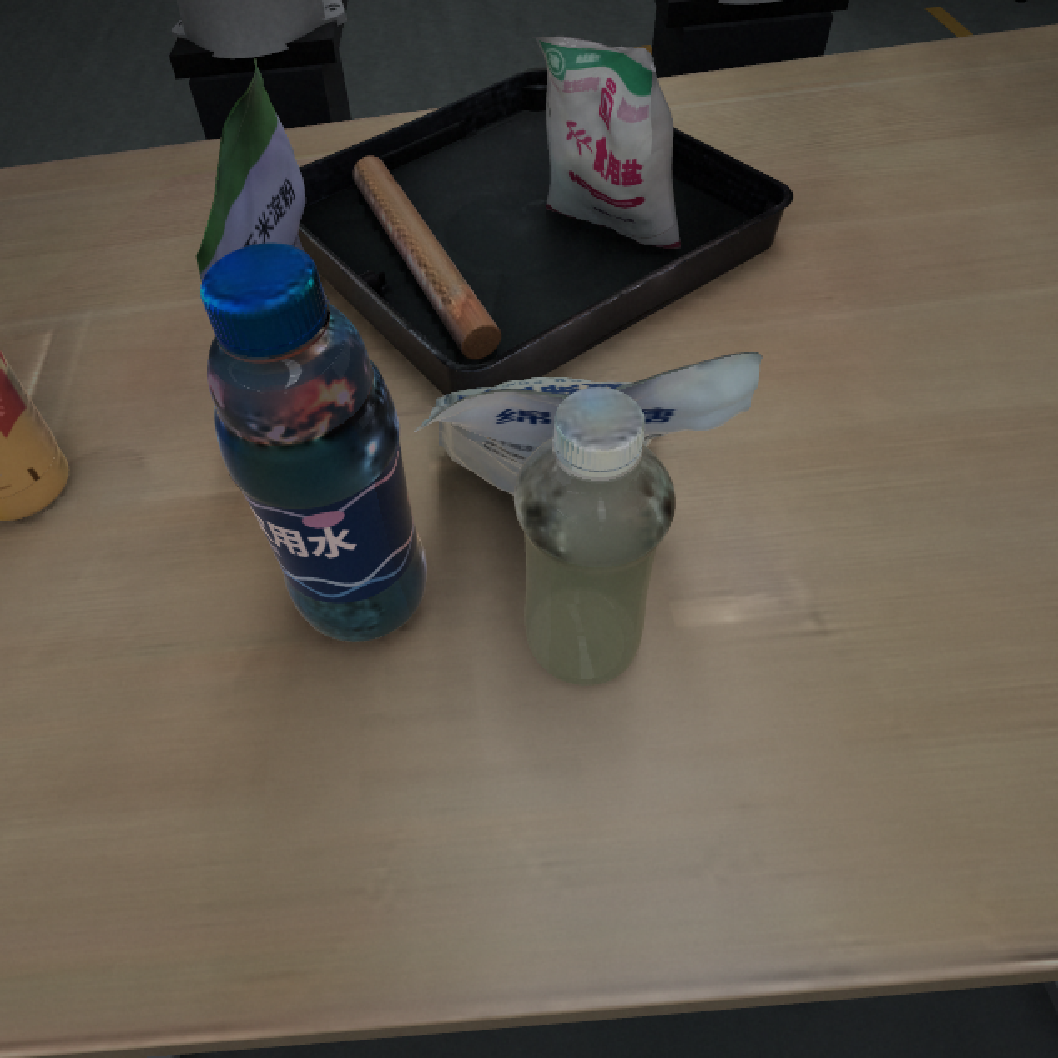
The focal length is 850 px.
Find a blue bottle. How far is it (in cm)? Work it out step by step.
Location: (351, 484)
Opposite edges: (248, 502), (402, 456)
Size in pixels = sqrt((402 - 248)^2 + (502 - 456)^2) = 161 px
True size: about 6.5 cm
Depth = focal length * true size / size in pixels = 850 * 6.5 / 161 = 34.3 cm
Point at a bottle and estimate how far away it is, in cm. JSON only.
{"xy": [573, 588], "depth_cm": 33.0}
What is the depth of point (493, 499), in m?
0.472
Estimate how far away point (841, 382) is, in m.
0.501
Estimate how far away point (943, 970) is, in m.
0.307
